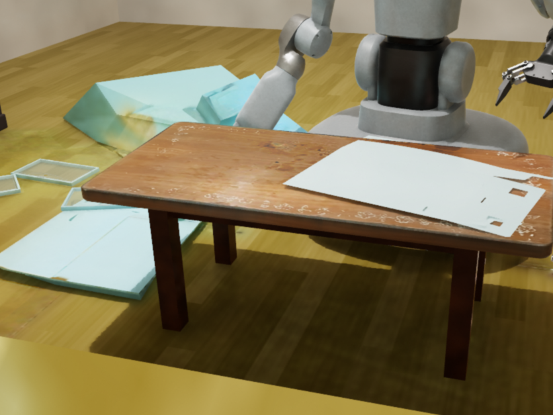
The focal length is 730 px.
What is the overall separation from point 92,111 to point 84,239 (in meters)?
0.83

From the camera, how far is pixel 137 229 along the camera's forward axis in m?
1.89

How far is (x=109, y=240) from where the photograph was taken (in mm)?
1835

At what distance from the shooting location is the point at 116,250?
1.78 meters

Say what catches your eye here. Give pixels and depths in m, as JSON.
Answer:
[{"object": "clear framed panel", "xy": [10, 184], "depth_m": 2.243}]

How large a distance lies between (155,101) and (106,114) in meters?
0.23

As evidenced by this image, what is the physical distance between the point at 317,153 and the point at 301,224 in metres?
0.31

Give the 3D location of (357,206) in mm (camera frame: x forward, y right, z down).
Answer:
(1268, 142, -1)

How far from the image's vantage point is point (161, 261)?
1.45 m

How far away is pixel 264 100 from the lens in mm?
1911

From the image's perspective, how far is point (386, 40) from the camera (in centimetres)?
173.9

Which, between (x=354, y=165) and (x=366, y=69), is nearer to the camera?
(x=354, y=165)

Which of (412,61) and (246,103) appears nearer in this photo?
(412,61)

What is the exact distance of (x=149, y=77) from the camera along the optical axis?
2.46m

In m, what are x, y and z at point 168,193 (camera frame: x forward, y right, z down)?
(1.348, -0.197, -0.025)

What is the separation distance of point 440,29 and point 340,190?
561 mm

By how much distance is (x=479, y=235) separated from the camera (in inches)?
45.29

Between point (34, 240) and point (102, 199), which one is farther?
point (34, 240)
